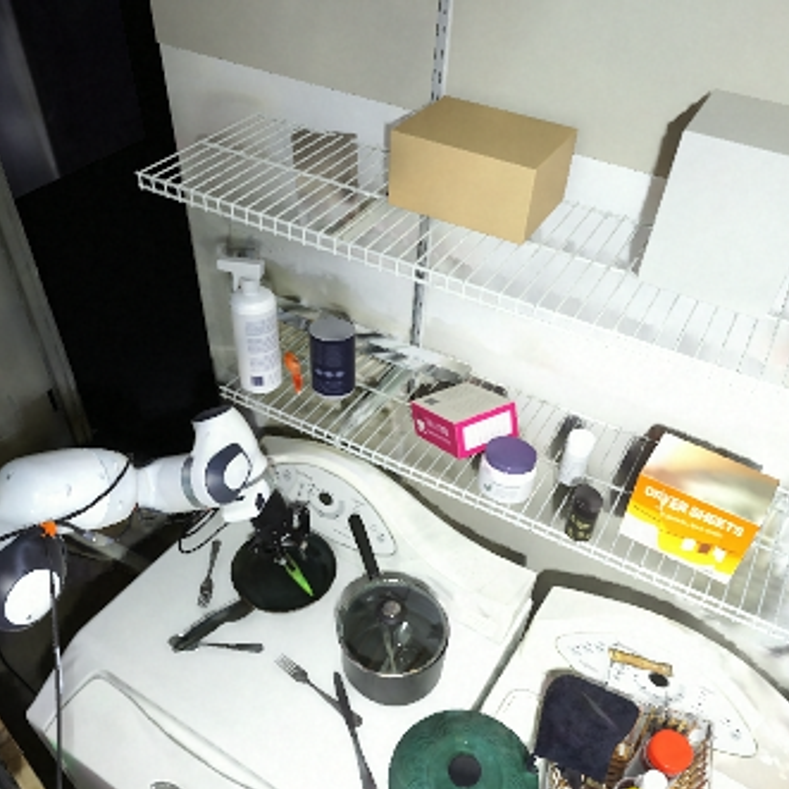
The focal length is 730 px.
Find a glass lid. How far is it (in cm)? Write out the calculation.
Pixel: (389, 640)
Endpoints: (336, 628), (448, 628)
Span in pixels = 448 - 336 = 112 px
Actual span ≈ 18.9 cm
Depth = focal length * actual span / span in pixels = 730 * 18.9 / 112 = 123.2 cm
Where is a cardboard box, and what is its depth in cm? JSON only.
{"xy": [523, 187], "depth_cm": 98.5}
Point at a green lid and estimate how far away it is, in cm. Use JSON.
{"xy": [468, 759], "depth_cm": 117.1}
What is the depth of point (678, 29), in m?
0.959
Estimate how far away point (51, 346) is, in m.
2.379
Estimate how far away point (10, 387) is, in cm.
230.2
